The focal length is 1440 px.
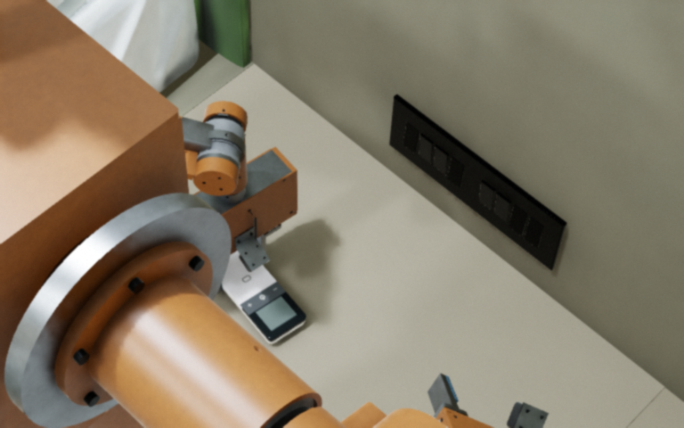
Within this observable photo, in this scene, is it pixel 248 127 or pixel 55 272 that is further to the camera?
pixel 248 127

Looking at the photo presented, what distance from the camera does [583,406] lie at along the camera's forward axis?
66.71 inches

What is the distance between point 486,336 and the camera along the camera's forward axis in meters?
1.744

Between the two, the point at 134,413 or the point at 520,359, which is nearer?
the point at 134,413

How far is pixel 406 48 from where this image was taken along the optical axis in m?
1.679

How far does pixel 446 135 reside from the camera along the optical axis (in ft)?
5.641

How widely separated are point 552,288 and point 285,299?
1.072ft

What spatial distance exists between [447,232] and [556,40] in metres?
0.422

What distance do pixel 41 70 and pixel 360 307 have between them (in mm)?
946

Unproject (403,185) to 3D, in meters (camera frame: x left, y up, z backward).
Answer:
(-0.079, 0.036, -1.869)

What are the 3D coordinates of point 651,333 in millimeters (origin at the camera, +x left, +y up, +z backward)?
(-357, -138, -1666)

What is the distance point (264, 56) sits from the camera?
194.7 centimetres

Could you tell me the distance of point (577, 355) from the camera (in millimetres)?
1733

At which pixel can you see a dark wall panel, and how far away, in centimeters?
(480, 176), 171.6 centimeters

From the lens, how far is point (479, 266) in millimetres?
1802

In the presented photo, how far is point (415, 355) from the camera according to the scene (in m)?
1.727

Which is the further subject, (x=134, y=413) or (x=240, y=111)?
(x=240, y=111)

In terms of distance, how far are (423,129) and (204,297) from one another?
36.32 inches
